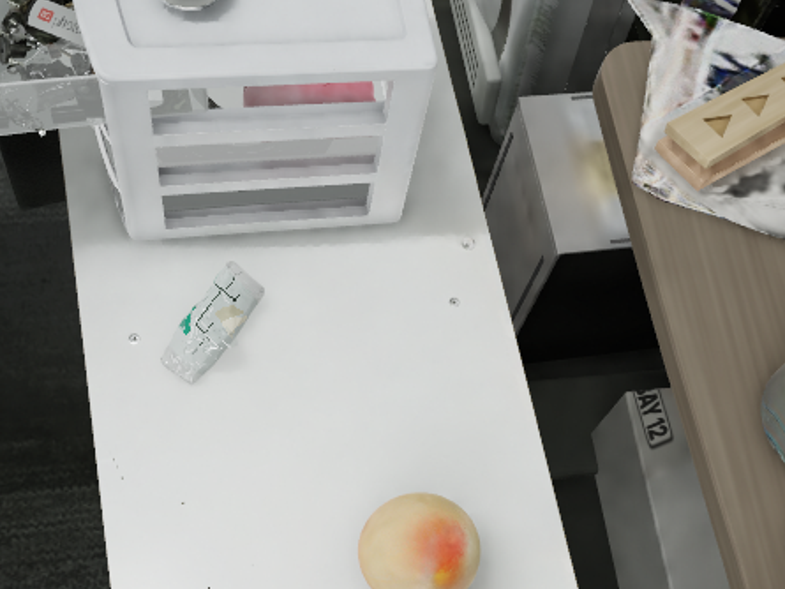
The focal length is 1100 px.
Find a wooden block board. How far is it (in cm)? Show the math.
Position in the image: (743, 113)
Opposite edges: (749, 80), (784, 142)
Size in pixels = √((784 − 749)² + (142 − 80)²) = 71 px
Physical size ≈ 6.5 cm
Depth = focal length × physical size ÷ size in pixels = 1100 × 6.5 ÷ 71 = 100.7 cm
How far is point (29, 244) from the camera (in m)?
1.599
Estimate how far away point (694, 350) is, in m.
0.897
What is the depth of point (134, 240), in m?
0.762
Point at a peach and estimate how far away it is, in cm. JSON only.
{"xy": [404, 538], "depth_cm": 64.6}
